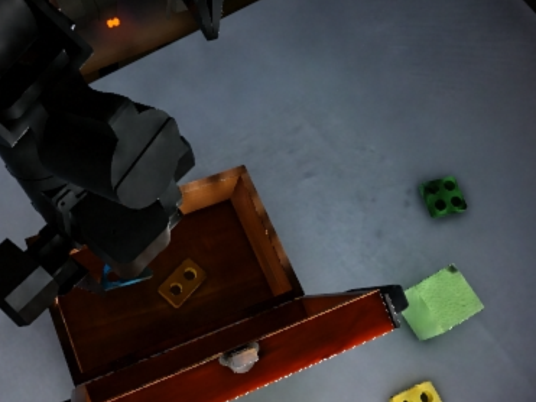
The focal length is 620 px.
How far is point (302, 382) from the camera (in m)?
0.594
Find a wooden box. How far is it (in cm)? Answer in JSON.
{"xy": [252, 327], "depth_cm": 53.2}
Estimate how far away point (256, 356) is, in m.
0.386
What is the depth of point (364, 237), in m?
0.652
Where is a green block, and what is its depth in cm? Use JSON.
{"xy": [432, 298], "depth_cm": 58.1}
